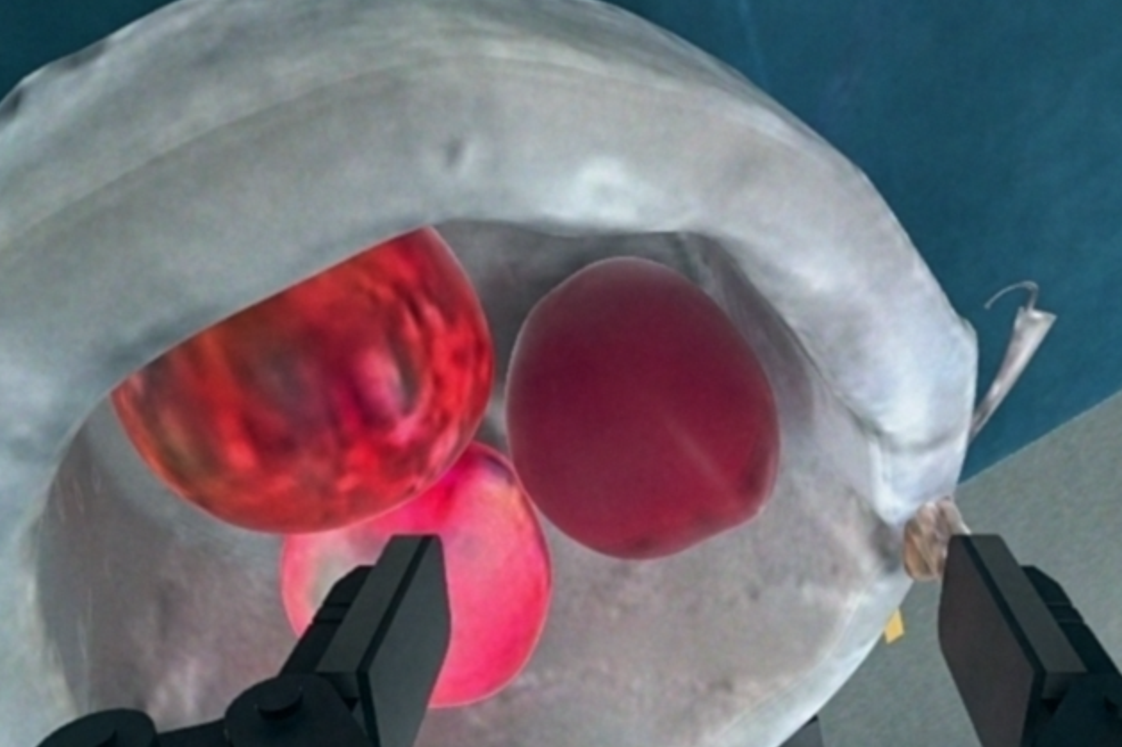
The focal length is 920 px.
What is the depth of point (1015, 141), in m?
0.308
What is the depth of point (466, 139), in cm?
11.8
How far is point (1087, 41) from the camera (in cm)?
29.2
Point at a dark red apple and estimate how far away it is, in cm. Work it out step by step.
Position in the image: (598, 362)
Endpoints: (572, 274), (696, 545)
Size in the image = sqrt((696 - 572)**2 + (545 - 274)**2) = 298 px
Real size ~ 7.4 cm
Depth = focal length * real size / size in the image = 920 * 7.4 / 298 = 22.8 cm
